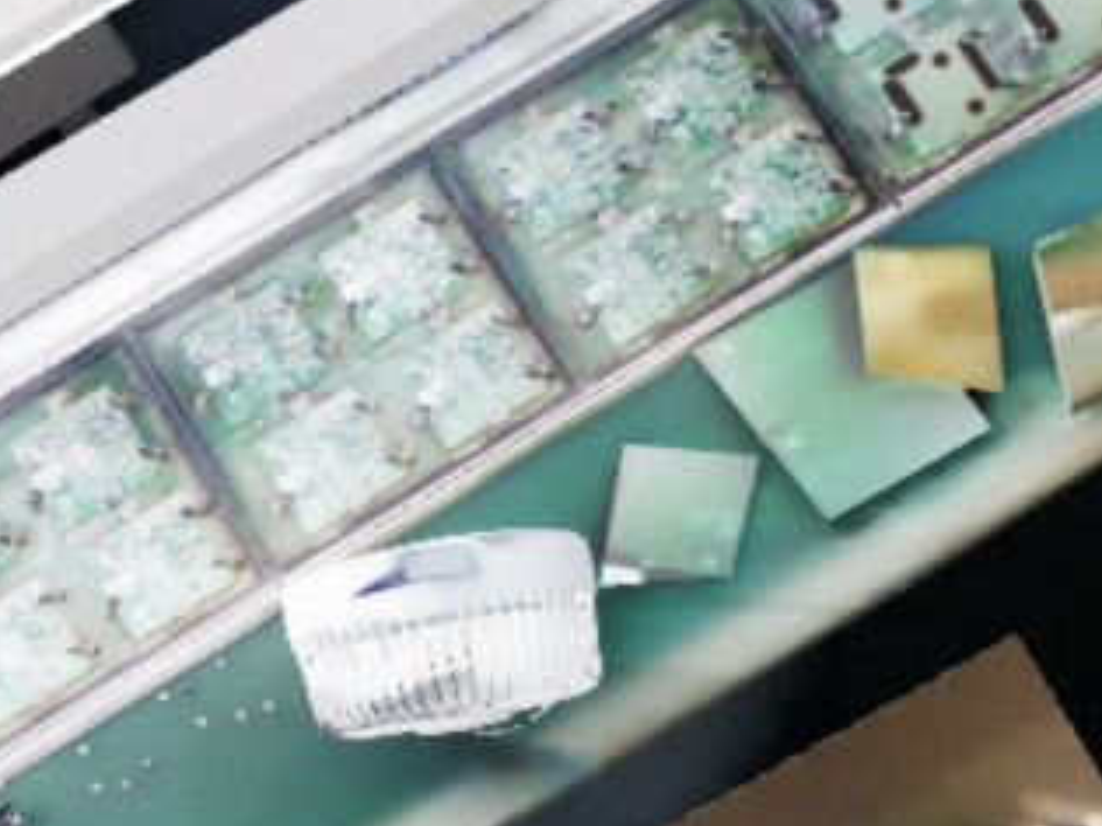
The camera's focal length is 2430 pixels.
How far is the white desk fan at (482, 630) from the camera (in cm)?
188.3
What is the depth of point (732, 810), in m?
2.207
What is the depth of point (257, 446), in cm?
211.0
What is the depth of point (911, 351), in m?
2.065
